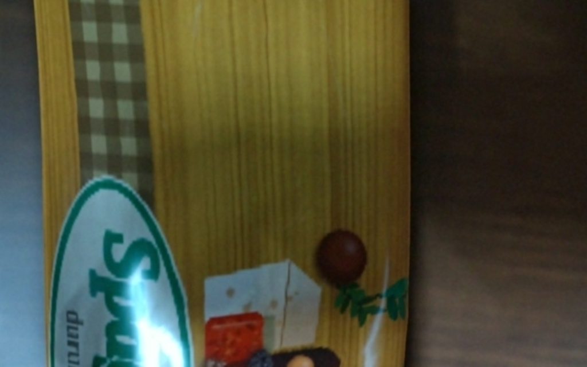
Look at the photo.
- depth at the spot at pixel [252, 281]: 93 millimeters
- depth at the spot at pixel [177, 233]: 92 millimeters
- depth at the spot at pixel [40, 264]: 125 millimeters
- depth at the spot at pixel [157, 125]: 90 millimeters
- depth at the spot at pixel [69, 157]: 94 millimeters
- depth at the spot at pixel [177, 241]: 92 millimeters
